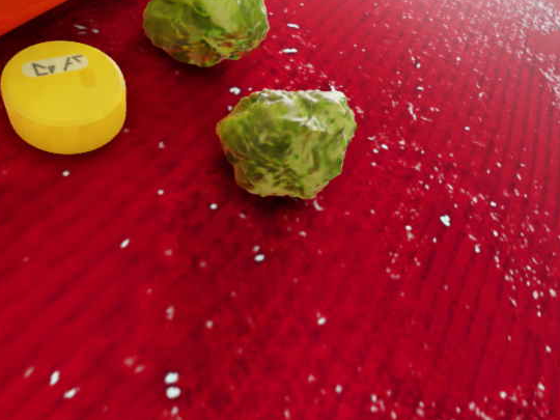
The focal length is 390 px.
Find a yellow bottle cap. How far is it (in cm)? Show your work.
Position in the image: (71, 78)
Edge pixels: (62, 41), (62, 153)
Size in pixels = 153 - 41 = 112 px
True size ~ 3.2 cm
Distance from the camera = focal length * true size / size in pixels = 390 * 3.2 / 112 = 11.1 cm
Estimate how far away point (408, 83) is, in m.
0.16
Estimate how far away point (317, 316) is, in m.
0.10
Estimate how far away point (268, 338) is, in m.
0.10
